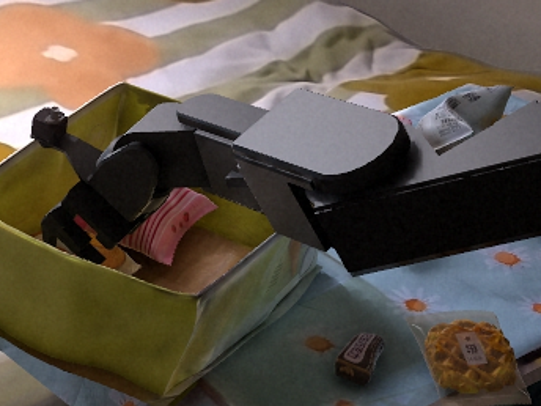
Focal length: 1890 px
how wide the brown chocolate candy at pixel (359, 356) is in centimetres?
3
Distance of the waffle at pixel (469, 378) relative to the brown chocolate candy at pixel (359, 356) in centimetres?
11
